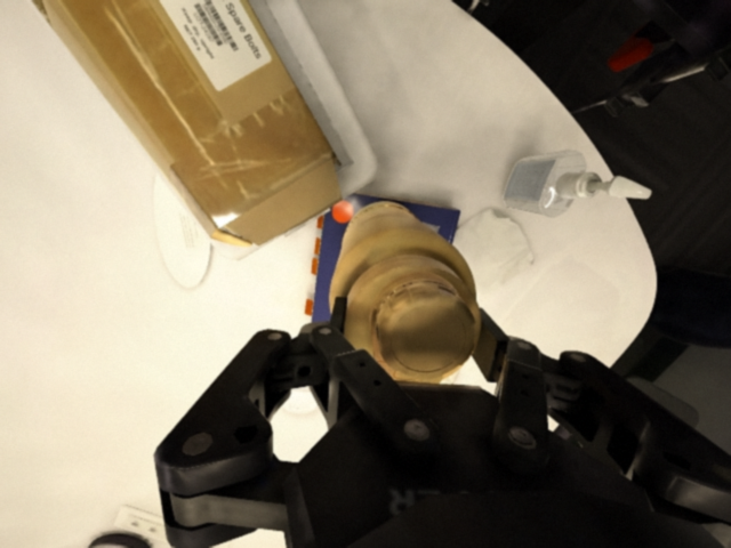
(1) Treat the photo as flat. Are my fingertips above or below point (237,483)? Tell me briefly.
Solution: In the photo, the fingertips are above point (237,483).
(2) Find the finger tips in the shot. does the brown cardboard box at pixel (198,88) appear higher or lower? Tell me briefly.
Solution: In the shot, the brown cardboard box at pixel (198,88) appears higher than the finger tips.
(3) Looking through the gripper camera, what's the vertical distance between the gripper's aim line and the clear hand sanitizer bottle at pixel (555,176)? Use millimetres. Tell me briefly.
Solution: 75 mm up relative to the gripper axis.
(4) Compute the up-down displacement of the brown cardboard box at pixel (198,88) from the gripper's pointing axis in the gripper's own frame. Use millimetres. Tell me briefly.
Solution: About 140 mm up.
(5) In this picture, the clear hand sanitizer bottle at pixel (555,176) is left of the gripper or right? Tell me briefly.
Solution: Right, judging by the image.
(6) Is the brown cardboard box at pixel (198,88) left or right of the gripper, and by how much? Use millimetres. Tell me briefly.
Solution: 152 mm left, approximately.
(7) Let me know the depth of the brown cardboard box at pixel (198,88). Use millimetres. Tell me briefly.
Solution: Roughly 231 mm from the viewpoint.
